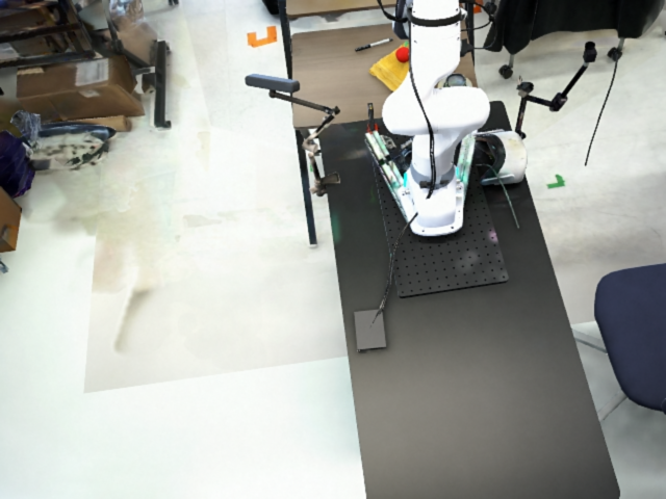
- Along the optical axis, what's the offset from point [39, 452] to point [213, 2] (metres)?
- About 1.17 m.
- Could you work out the distance between point [342, 342] and point [28, 311] (metres)?
- About 1.32 m.
- Is point [442, 115] at a shallower depth than point [532, 190]?
- Yes.
- What's the z-distance of point [494, 246] from the camera (metres)?
- About 1.86 m.
